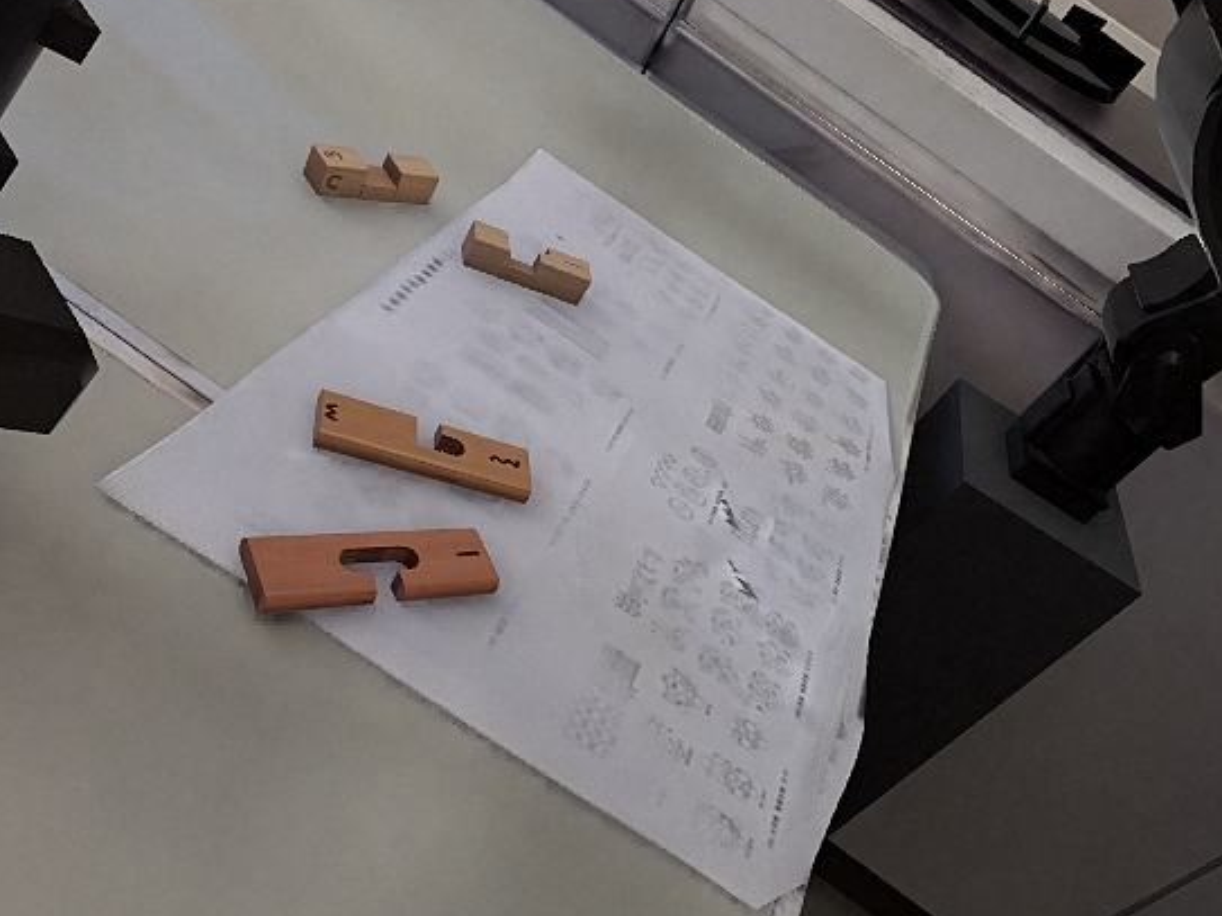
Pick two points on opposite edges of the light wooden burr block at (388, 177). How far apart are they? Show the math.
Real span ≈ 7.0 cm
Opposite edges: (303, 167), (438, 184)
Span in the image = √((438 − 303)² + (184 − 167)²) = 136 px
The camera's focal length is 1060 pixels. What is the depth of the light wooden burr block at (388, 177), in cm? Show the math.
Distance = focal length × real span / span in the image = 1060 × 7.0 / 136 = 54.6 cm
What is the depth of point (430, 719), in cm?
35.2
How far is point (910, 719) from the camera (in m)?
0.788
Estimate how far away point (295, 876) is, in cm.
29.5
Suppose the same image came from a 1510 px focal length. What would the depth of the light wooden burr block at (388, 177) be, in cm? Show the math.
Distance = focal length × real span / span in the image = 1510 × 7.0 / 136 = 77.7 cm
